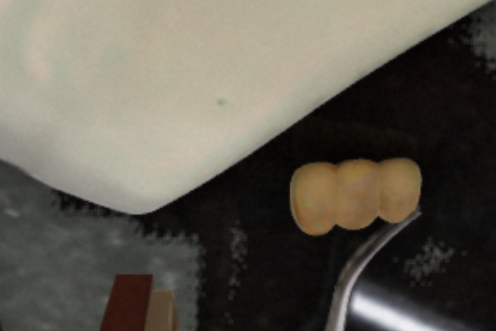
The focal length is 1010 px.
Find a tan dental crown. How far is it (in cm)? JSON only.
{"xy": [352, 187], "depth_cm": 14.7}
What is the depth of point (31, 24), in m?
0.129
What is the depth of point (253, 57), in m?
0.129
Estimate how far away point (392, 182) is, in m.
0.148
